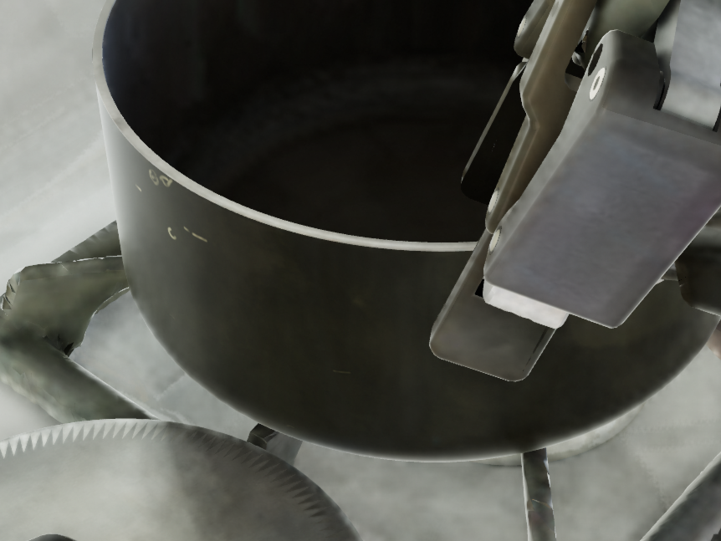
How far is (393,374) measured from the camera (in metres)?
0.411

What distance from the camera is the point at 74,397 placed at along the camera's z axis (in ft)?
1.627

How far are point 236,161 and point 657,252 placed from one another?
276 millimetres

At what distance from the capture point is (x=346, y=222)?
52.0 cm

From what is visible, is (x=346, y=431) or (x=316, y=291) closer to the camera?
(x=316, y=291)

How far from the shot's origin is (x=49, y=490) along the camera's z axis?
0.439 meters

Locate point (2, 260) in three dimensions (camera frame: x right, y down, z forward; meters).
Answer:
(-0.118, -0.003, 0.556)

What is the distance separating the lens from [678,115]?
0.260 m

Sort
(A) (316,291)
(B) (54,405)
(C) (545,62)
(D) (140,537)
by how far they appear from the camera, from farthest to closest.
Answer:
(B) (54,405) → (D) (140,537) → (A) (316,291) → (C) (545,62)

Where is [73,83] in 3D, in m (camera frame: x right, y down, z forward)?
(-0.100, -0.065, 0.583)

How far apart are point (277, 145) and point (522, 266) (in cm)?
26.4

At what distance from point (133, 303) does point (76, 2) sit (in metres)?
0.105

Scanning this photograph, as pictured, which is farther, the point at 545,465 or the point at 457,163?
the point at 457,163

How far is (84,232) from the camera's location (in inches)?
22.32

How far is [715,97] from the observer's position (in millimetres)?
262

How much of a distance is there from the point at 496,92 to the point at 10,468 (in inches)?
8.40

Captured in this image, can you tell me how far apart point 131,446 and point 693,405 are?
195 millimetres

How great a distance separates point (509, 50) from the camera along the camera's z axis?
556mm

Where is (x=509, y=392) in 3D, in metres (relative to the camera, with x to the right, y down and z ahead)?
(0.037, 0.031, 0.416)

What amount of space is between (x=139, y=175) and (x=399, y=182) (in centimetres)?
13.4

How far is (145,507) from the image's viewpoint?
43.2cm

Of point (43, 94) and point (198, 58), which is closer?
point (198, 58)

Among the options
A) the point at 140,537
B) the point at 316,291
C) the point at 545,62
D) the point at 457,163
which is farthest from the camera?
the point at 457,163
